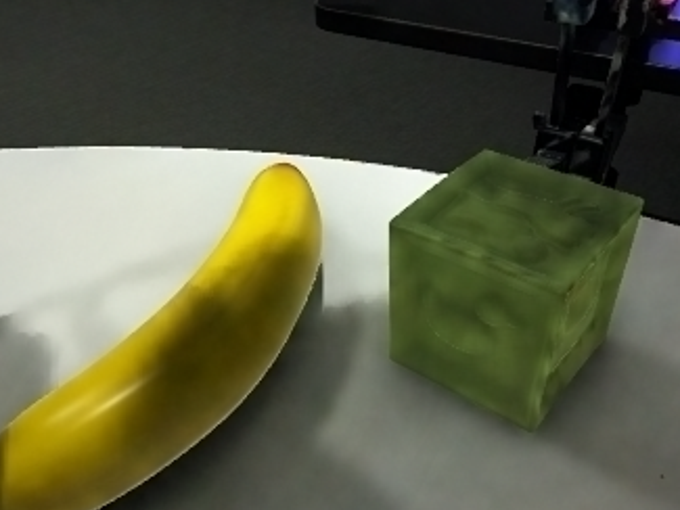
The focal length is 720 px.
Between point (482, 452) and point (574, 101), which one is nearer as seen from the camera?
point (482, 452)

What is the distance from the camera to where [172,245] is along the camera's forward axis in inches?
11.47

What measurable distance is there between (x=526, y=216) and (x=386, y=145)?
1868mm

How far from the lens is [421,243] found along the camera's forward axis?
0.197 m

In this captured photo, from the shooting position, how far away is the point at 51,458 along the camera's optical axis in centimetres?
16.9

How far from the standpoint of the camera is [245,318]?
20.4cm

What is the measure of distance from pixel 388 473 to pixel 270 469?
0.032 m

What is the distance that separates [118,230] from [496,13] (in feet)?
0.979

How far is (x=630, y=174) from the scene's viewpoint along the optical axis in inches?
72.74

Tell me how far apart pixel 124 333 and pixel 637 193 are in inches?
68.30

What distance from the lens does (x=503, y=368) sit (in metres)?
0.202

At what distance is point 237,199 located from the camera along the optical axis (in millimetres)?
319

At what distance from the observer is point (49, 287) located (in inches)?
10.70

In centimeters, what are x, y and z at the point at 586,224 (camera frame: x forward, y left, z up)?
(19.5, -6.8, 0.8)

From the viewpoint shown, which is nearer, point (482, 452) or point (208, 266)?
point (482, 452)

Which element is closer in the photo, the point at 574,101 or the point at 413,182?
the point at 413,182

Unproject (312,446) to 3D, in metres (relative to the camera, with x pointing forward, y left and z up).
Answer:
(0.204, 0.008, -0.055)
